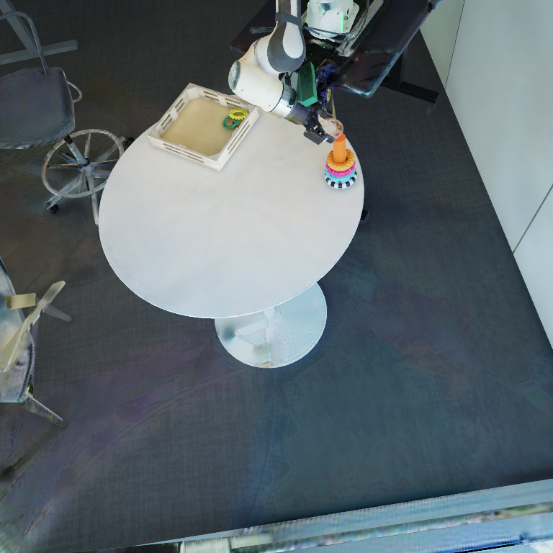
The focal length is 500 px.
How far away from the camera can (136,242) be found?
1672 mm

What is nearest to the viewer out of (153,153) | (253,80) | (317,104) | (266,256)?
(253,80)

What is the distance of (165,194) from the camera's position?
1.748 m

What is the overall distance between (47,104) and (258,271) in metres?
1.668

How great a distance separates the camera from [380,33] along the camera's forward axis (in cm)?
194.9

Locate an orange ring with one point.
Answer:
(351,158)

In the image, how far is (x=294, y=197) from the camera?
167.1 centimetres

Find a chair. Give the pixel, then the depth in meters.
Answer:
(47, 102), 2.509 meters

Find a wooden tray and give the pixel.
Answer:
(206,145)

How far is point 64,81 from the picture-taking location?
2.565m

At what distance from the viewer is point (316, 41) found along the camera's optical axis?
194.9cm

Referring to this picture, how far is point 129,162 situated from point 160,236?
1.191ft

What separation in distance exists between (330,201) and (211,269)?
0.450 m

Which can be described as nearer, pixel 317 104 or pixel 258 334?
pixel 317 104

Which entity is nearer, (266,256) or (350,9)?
(266,256)

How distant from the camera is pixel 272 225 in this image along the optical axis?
64.31 inches

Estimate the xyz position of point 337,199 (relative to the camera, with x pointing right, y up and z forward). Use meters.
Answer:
(0.200, 0.254, 1.647)

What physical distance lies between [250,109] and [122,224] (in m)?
0.614

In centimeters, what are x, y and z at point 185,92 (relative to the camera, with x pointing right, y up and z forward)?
(-34.4, 69.5, 189.1)

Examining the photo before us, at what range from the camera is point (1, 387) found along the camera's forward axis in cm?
224.5
